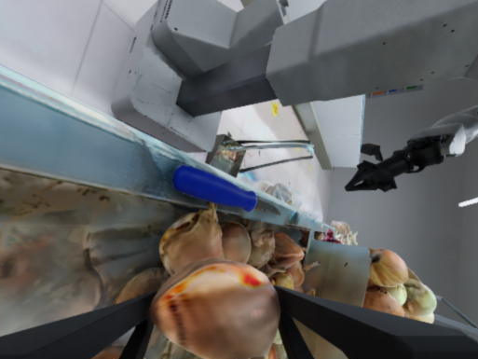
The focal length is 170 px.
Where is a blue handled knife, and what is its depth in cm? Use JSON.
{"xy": [196, 187], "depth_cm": 15.4}
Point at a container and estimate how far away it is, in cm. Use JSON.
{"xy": [220, 161], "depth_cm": 145.8}
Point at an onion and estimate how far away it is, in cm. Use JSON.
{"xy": [230, 310], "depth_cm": 7.6}
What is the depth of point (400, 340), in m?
0.035
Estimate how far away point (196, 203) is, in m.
0.181
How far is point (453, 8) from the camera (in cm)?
28.4
